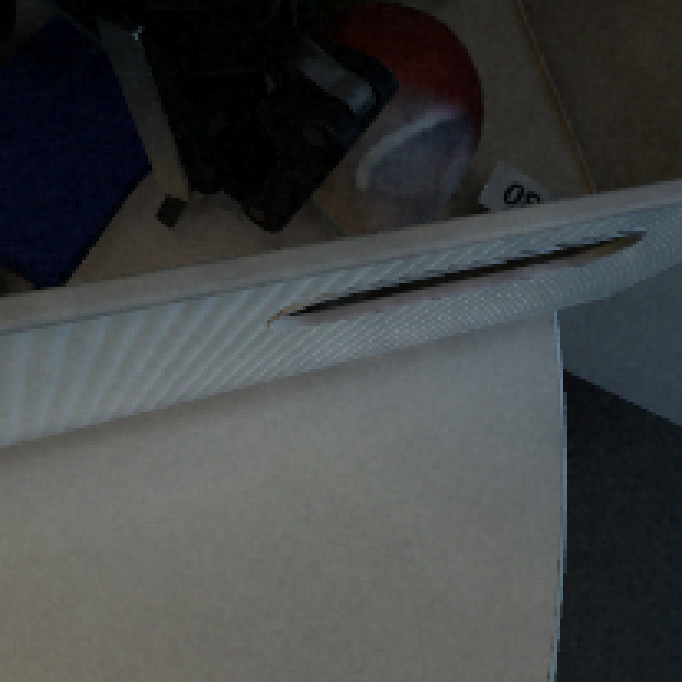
Prompt: Tell me the distance from the viewpoint to point (512,54). Answer in a sentence.
Response: The camera is 36.5 cm from point (512,54).

Prompt: Tell me the distance from the viewpoint to point (571,653). Answer in a sentence.
Response: The camera is 145.4 cm from point (571,653).

Prompt: Tell me the distance from the viewpoint to point (677,443). Answer in a sentence.
Response: The camera is 161.6 cm from point (677,443).

Prompt: Tell me the distance from the viewpoint to point (116,57). Answer in a sentence.
Response: The camera is 19.6 cm from point (116,57).

Prompt: Tell me the distance from the viewpoint to point (621,163). Answer in a sentence.
Response: The camera is 33.4 cm from point (621,163).

Prompt: Tell me the distance from the viewpoint to point (644,350). Answer in a sentence.
Response: The camera is 140.3 cm from point (644,350).

